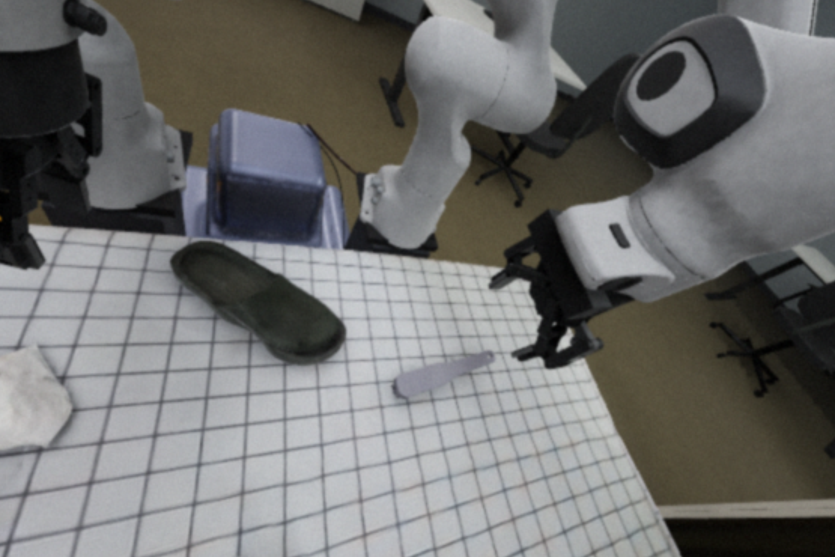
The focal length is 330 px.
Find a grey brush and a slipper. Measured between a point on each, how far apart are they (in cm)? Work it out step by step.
Grey brush: pixel (414, 380), depth ~ 52.4 cm
Slipper: pixel (321, 334), depth ~ 49.2 cm
Difference across the image ~ 15.9 cm
Depth difference = 52.4 - 49.2 = 3.2 cm
Total distance = sqrt(difference across the image**2 + depth difference**2) = sqrt(15.9**2 + 3.2**2) = 16.2 cm
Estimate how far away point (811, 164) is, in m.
0.178
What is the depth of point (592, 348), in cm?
31.8
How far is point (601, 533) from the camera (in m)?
0.563
